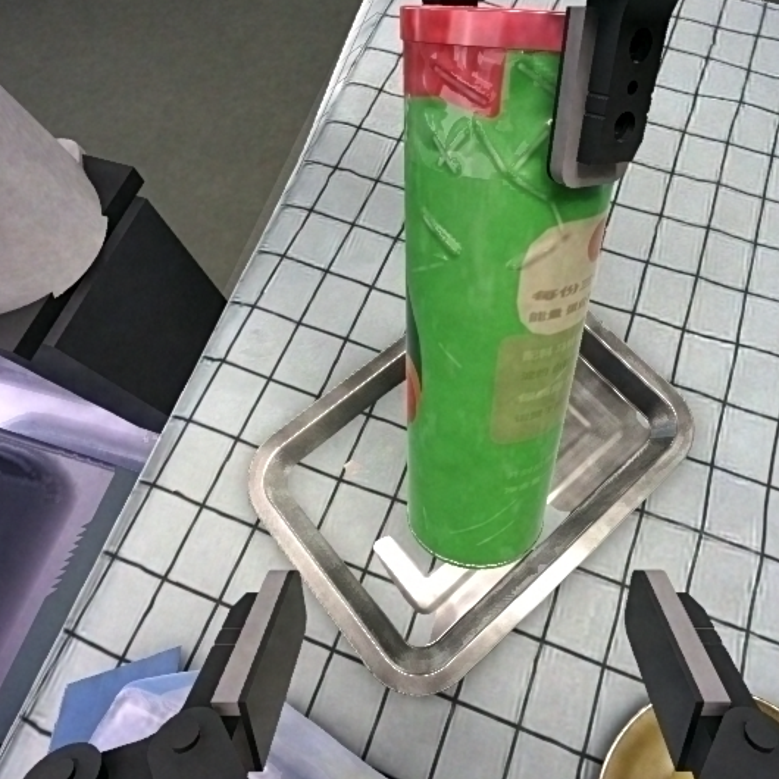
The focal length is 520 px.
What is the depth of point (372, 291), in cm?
39.0
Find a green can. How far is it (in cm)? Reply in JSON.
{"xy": [512, 331], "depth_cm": 16.5}
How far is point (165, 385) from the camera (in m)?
0.516
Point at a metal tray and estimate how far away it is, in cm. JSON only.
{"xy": [615, 466], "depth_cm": 34.4}
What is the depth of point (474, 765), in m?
0.287
